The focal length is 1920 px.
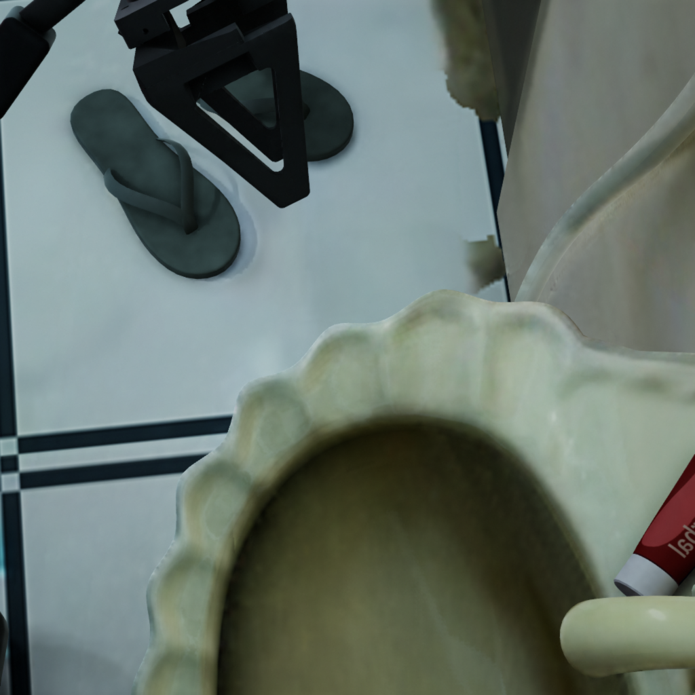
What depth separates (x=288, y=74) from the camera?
0.781 metres

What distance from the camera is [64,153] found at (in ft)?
7.067

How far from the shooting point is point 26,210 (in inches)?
83.73

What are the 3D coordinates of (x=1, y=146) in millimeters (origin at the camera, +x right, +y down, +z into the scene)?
(-389, -226, 2156)

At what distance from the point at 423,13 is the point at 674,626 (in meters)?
1.462

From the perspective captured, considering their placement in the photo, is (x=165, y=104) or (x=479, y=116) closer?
(x=165, y=104)

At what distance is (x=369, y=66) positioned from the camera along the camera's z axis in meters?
2.204

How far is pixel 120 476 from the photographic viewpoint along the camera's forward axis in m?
2.013

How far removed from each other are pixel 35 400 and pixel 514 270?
0.529 metres

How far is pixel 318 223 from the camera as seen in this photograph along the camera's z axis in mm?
2128

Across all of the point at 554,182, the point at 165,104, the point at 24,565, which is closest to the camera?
the point at 165,104

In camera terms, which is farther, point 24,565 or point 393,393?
point 24,565

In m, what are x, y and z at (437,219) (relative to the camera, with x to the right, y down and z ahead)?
(0.100, -0.142, 2.133)

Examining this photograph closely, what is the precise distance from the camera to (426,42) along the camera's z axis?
2.218 meters

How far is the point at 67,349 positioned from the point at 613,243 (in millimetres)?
750

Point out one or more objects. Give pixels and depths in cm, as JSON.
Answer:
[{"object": "grey slipper", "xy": [193, 233], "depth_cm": 210.2}, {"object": "cream tap", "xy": [625, 639], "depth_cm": 87.0}]

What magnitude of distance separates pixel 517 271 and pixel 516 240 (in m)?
0.036

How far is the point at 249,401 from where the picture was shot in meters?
1.149
